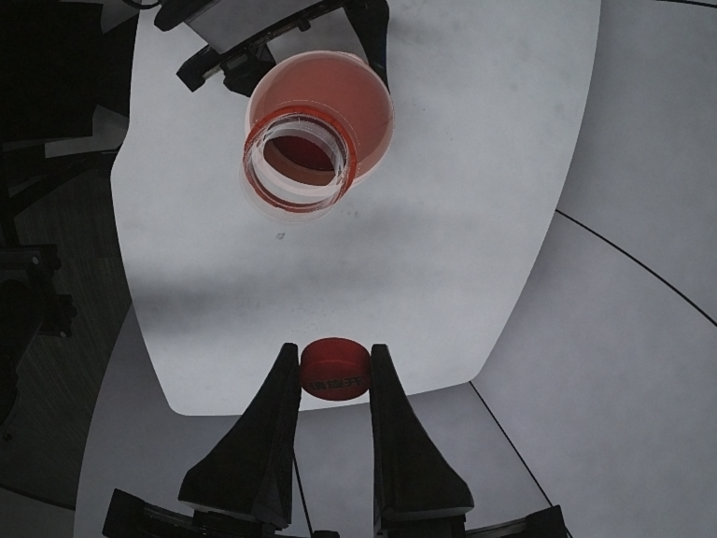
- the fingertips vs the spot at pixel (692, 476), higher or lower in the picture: Higher.
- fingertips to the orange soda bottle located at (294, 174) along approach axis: 0.060 m.
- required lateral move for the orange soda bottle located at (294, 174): Left.
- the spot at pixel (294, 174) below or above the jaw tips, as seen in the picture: Above.
